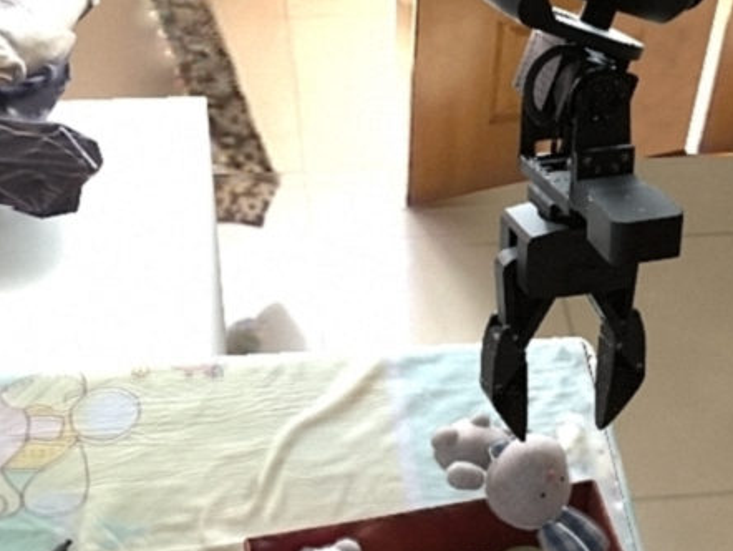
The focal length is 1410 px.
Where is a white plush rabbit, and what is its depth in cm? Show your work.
Position in the image: (524, 472)
Edges: (450, 419), (608, 548)
Apparent span = sqrt((608 - 450)^2 + (548 - 419)^2) = 204 px
True span ≈ 15.8 cm
Distance from the camera = focal length * true span / apparent span = 1410 * 15.8 / 204 = 109.2 cm
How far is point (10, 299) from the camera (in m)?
1.66
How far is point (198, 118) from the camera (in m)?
1.92
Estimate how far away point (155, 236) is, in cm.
175.1
